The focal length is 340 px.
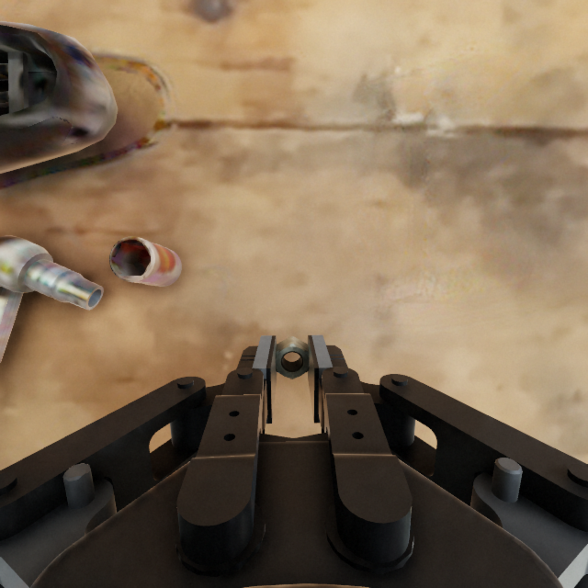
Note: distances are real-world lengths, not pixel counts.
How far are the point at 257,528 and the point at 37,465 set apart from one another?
0.052 m

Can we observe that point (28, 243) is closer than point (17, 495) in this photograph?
No

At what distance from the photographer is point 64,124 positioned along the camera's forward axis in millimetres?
151

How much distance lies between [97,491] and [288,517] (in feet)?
0.149

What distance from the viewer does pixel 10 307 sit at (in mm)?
178

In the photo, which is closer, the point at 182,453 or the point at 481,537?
the point at 481,537

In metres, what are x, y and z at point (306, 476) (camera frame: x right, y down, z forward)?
(0.003, 0.038, 0.072)

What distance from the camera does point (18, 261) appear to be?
0.169 m

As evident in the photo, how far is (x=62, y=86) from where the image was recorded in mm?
144

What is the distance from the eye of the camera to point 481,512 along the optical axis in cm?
7.4

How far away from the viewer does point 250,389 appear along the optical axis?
0.106m

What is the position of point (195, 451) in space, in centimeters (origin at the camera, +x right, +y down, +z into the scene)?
(-3.1, 4.9, 10.7)

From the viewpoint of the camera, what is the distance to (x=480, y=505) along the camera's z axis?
0.074 m

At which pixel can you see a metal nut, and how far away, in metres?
(288, 344), 0.149 metres

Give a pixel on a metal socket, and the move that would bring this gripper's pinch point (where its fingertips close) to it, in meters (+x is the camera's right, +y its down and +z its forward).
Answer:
(163, 265), offset (-0.063, -0.044, 0.016)

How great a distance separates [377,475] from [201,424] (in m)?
0.064

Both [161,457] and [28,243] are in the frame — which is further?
[28,243]

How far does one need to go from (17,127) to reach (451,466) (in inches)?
8.06

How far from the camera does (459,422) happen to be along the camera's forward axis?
0.088 meters
